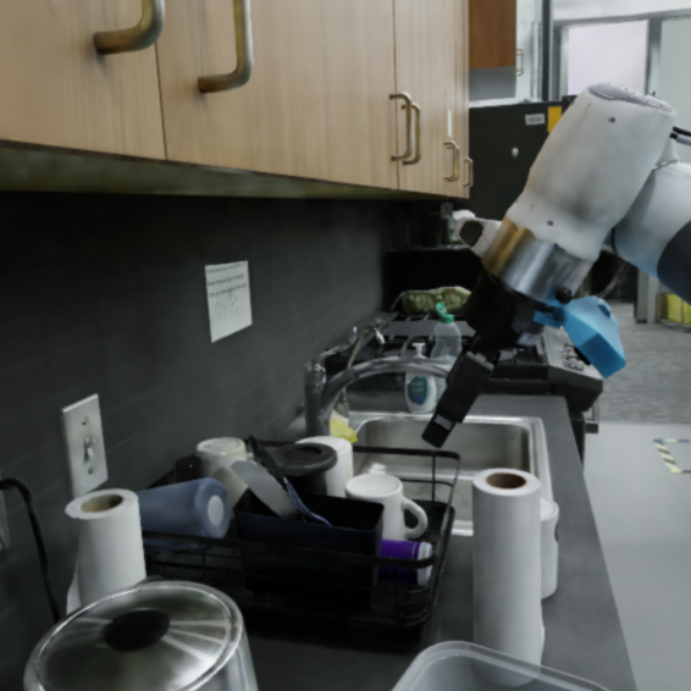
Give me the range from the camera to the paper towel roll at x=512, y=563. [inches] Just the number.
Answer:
24.5
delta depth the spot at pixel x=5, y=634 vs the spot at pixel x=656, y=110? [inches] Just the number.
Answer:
6.5
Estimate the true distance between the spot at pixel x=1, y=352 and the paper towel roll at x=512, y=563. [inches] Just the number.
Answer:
21.3
